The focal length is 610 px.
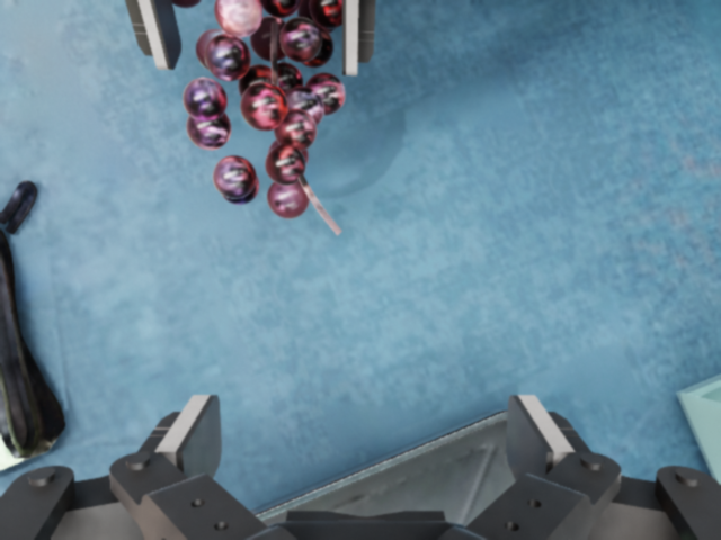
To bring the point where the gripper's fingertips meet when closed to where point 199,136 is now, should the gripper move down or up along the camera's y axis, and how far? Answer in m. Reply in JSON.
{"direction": "up", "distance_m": 0.104}

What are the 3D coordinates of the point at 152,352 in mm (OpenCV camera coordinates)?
(-124, 49, 362)

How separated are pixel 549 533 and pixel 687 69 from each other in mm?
361

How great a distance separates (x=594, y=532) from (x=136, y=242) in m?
0.308

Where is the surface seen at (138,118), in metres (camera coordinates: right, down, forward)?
(-0.136, -0.092, 0.370)

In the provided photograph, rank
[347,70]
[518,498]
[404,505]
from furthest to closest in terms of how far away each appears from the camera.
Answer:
[404,505]
[347,70]
[518,498]

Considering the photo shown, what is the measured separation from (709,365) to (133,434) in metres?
0.346

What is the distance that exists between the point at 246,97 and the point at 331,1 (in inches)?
2.34

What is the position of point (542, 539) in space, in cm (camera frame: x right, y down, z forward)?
(3.0, 4.5, 10.1)

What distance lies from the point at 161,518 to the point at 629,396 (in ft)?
1.054

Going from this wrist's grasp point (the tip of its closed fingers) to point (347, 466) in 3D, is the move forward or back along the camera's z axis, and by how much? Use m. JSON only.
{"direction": "forward", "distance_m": 0.172}

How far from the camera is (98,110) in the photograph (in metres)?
0.370

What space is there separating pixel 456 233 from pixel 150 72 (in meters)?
0.212

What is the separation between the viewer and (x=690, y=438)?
36.1cm

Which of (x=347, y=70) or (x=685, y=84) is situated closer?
(x=347, y=70)

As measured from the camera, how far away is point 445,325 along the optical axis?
1.193ft

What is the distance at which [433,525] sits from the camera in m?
0.114

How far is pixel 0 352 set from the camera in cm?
35.3

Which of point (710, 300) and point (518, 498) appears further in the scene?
point (710, 300)

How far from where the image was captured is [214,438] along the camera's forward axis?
0.173 metres

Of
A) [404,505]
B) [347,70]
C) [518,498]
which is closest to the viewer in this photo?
[518,498]

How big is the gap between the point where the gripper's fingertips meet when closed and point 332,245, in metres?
0.190

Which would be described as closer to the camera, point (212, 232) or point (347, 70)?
point (347, 70)

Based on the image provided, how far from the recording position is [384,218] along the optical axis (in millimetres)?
367

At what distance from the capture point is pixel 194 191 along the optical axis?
36.7cm

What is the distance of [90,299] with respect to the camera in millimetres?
364

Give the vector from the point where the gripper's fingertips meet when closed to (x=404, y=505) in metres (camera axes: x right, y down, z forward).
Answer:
(0.025, 0.092, 0.165)
